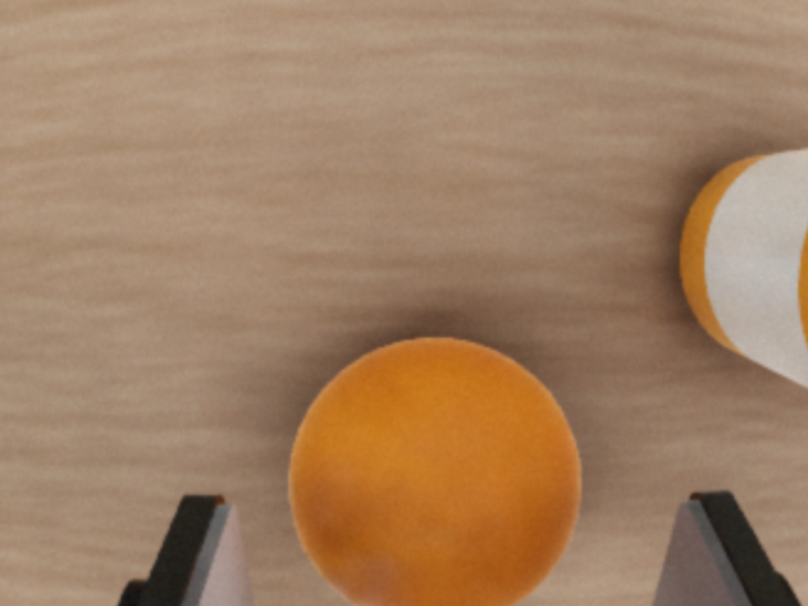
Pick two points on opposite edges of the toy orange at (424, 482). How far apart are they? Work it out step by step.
Real size ≈ 4.6 cm
Endpoints: (288, 482), (581, 482)
Size in pixels = 581 − 288 = 293 px
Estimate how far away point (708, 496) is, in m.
0.094
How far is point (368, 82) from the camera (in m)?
0.131
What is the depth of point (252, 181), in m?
0.134
